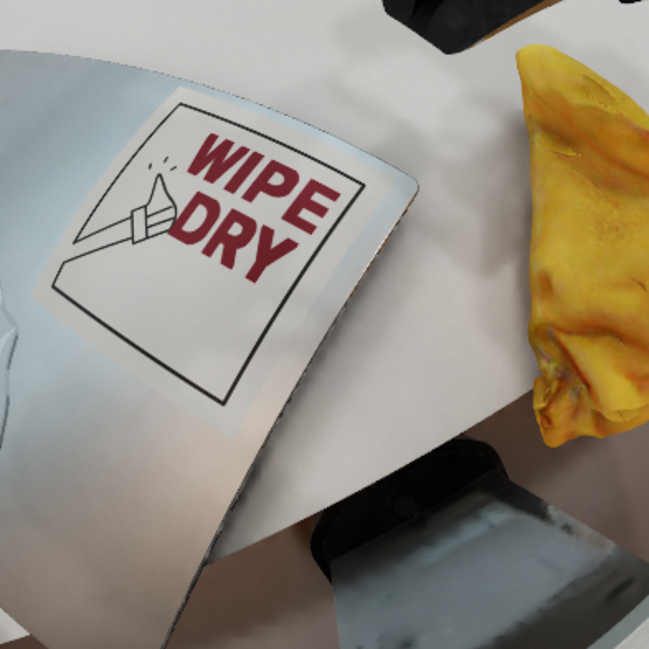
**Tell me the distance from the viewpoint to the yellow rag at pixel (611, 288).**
approximately 89 mm

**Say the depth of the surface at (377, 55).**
approximately 144 mm

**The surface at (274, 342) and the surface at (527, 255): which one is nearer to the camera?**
the surface at (274, 342)

